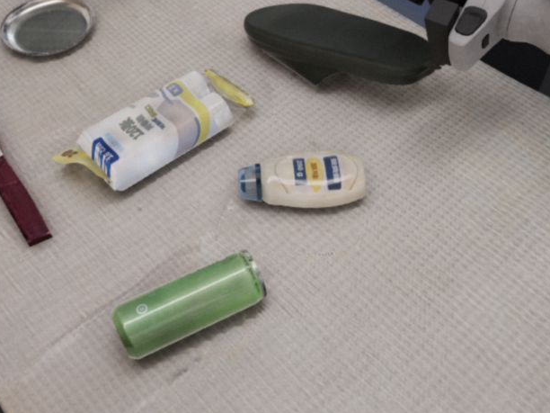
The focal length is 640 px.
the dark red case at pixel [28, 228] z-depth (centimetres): 72.3
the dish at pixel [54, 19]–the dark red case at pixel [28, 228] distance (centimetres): 38.8
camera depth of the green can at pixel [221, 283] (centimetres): 62.1
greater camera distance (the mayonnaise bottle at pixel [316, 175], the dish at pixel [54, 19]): dish
